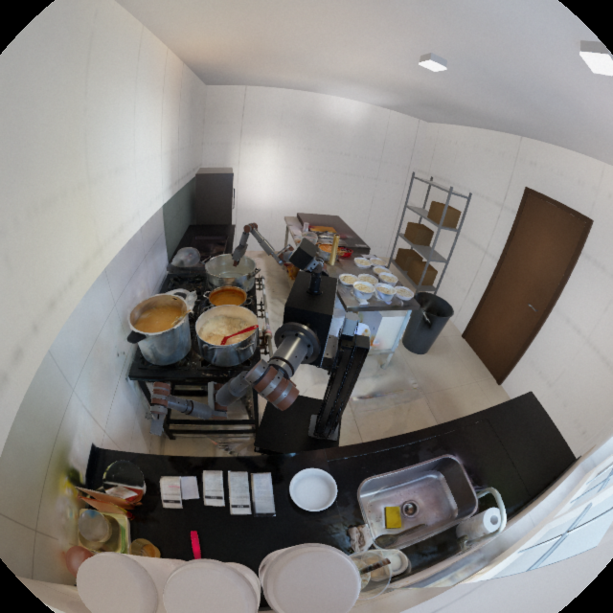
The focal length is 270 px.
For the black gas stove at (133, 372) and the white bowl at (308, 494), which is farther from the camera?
black gas stove
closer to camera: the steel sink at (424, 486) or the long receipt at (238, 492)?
long receipt
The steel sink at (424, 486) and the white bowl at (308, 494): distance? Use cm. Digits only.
65.1
